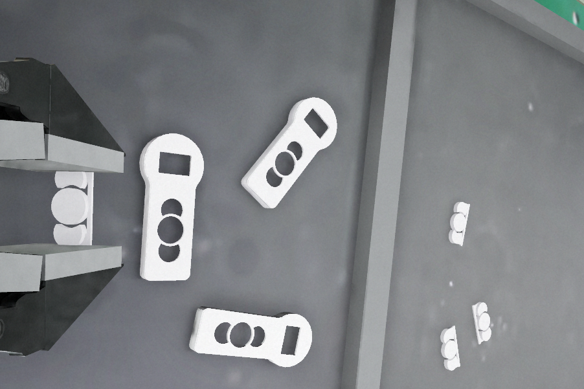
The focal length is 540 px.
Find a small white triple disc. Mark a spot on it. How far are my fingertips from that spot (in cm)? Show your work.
Where the fingertips would meet: pixel (77, 208), depth: about 16.0 cm
Small white triple disc: pixel (65, 202), depth: about 15.9 cm
Ahead = object depth - fingertip depth = 15.9 - 16.0 = -0.1 cm
Right of the fingertips: about -0.3 cm
Down from the fingertips: about -0.2 cm
Total distance = sqrt(ahead^2 + right^2 + down^2) = sqrt((-0.1)^2 + (-0.3)^2 + (-0.2)^2) = 0.4 cm
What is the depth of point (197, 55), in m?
0.22
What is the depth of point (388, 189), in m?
0.27
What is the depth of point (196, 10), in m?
0.22
